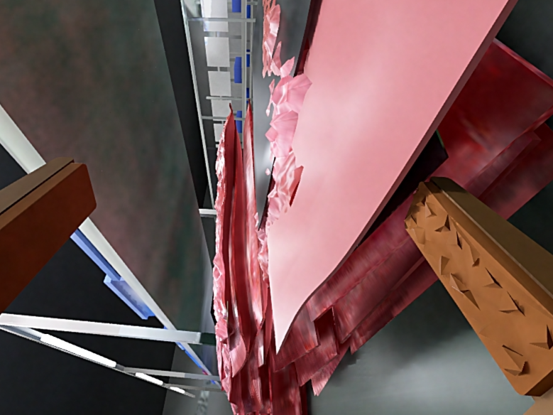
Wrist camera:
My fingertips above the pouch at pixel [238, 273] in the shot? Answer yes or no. yes
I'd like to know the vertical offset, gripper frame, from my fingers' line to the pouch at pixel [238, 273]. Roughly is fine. 17 centimeters down
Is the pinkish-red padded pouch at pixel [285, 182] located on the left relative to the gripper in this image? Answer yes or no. no
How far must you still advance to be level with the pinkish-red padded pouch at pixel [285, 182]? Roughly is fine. 7 centimeters
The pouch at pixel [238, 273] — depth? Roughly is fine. 26 centimeters
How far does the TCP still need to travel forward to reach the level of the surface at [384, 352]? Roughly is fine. 4 centimeters
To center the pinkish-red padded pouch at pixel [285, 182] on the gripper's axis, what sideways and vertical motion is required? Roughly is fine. 2 centimeters right, 4 centimeters down
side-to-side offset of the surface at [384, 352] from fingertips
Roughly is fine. 8 centimeters right
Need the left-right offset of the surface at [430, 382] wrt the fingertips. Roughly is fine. 8 centimeters right
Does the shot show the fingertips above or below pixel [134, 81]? below
